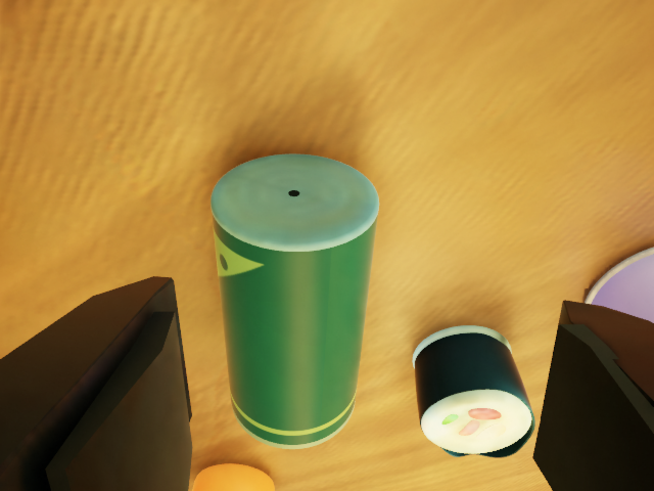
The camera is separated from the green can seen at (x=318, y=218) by 12 centimeters.
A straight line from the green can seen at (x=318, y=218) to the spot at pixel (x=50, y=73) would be 8 centimeters long.
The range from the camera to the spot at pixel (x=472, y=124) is 14 centimeters.
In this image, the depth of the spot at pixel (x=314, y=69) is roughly 13 centimeters.
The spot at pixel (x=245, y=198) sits 13 centimeters from the camera.
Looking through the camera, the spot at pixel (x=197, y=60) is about 13 centimeters away.
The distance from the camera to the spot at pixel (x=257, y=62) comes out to 13 centimeters.
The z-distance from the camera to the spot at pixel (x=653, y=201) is 16 centimeters.
